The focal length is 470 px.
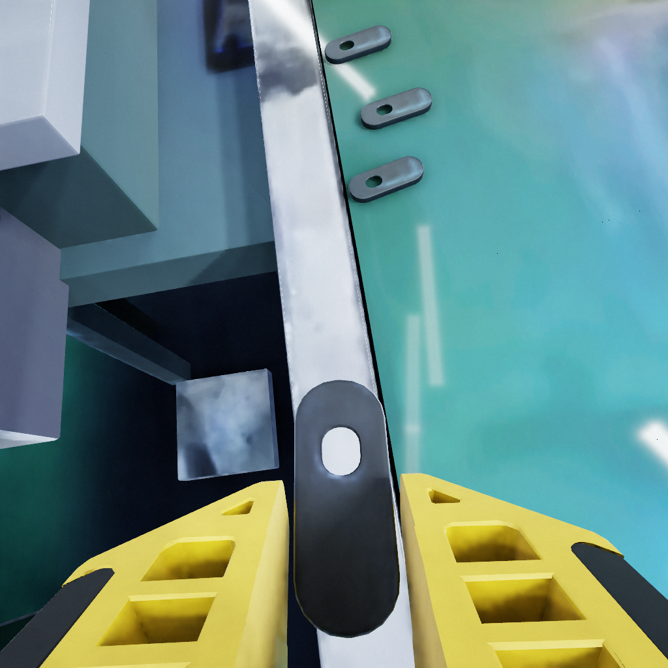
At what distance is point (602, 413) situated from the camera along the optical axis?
24.3 cm

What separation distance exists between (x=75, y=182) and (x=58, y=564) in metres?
0.956

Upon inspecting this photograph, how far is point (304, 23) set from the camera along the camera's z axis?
35.8cm

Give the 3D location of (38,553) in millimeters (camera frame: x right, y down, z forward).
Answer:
(-609, 453, 970)

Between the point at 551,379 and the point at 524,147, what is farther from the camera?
the point at 524,147

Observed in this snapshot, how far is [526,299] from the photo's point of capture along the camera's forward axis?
267mm

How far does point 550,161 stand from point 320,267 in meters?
0.158

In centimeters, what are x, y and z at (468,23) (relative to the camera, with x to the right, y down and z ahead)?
(9.6, -22.3, 33.7)

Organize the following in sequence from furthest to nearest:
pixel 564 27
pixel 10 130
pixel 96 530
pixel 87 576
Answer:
pixel 96 530
pixel 564 27
pixel 10 130
pixel 87 576

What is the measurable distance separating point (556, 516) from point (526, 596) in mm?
201

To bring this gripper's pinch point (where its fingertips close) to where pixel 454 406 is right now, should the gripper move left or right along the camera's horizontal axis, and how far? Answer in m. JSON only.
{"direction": "right", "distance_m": 0.063}

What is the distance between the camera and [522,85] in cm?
31.5

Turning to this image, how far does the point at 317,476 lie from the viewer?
0.314ft

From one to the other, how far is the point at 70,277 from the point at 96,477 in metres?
0.799

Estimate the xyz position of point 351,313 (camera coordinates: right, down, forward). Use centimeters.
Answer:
(1.0, -1.2, 28.0)

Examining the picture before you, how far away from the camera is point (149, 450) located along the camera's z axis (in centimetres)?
101.0

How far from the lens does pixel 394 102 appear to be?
31.6 centimetres

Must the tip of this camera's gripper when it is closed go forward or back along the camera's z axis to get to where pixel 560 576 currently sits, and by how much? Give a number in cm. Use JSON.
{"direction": "back", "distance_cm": 3.7}

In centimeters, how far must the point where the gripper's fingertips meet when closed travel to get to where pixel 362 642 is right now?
17.7

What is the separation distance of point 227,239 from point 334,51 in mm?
155

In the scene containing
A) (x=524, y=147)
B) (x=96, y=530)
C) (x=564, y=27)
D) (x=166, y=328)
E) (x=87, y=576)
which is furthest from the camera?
(x=166, y=328)

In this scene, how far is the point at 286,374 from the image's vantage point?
40.42 inches

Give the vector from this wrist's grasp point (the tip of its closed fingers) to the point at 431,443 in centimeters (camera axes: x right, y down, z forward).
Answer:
(5.0, 2.7, 15.5)

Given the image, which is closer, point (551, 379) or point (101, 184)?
point (551, 379)

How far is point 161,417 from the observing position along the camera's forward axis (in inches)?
40.55

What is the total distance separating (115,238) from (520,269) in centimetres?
29.3

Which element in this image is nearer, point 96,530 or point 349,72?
point 349,72
